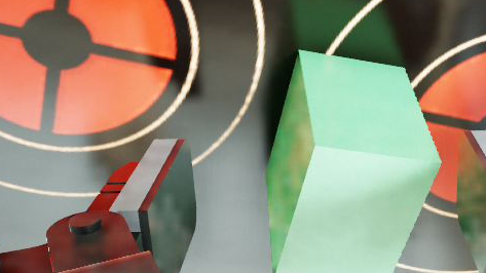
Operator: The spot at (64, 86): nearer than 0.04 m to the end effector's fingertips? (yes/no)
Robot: No.
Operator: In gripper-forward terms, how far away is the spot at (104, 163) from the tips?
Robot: About 0.023 m.
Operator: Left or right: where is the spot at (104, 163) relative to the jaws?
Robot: Left.
